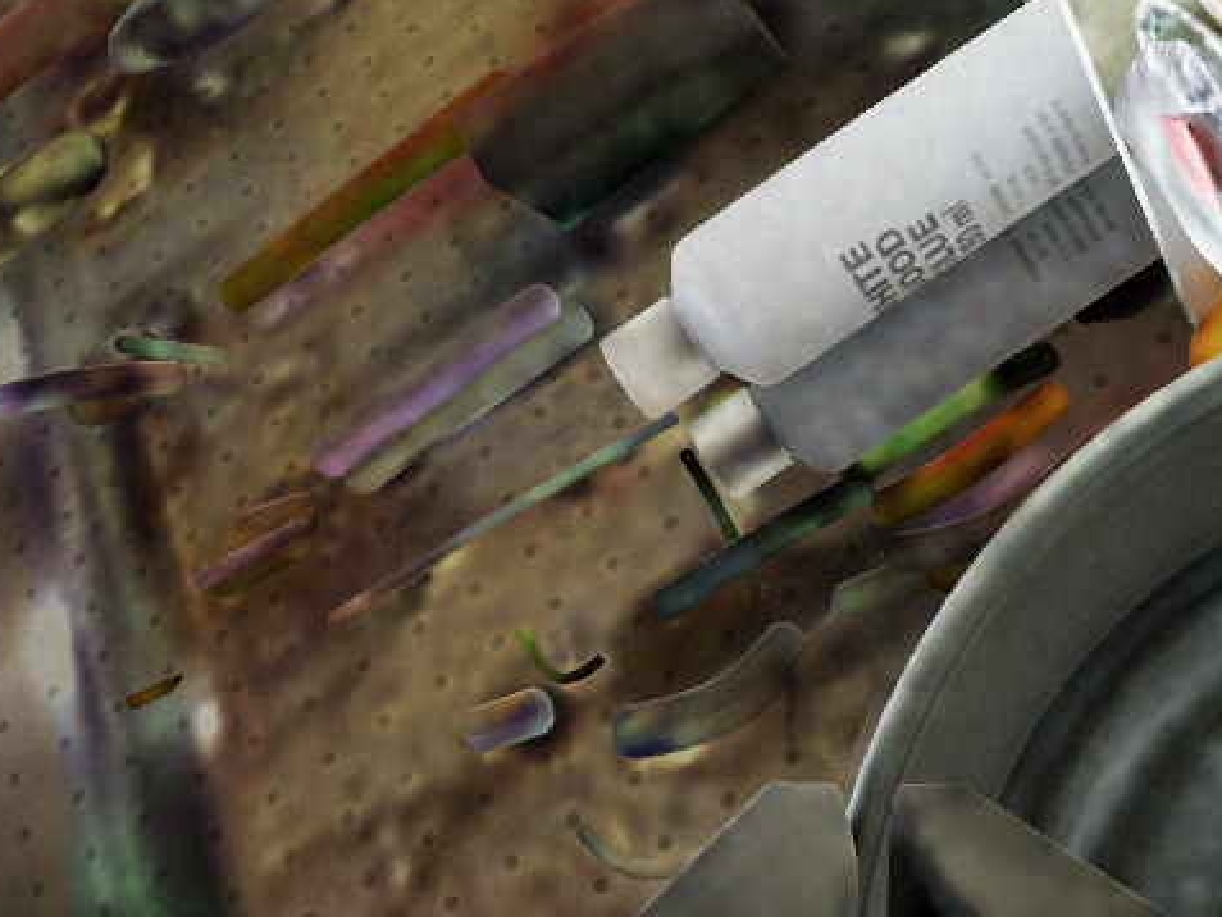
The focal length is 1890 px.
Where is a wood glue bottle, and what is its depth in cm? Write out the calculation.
Pixel: (946, 144)
Edge pixels: (810, 148), (909, 293)
Size in the image = √((909 − 810)² + (293 − 148)²) = 176 px
Real size ≈ 5.0 cm
Depth = focal length × real size / size in the image = 1890 × 5.0 / 176 = 53.7 cm
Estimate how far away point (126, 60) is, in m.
0.840
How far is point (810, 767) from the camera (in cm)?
60.8
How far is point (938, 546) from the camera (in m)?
0.603
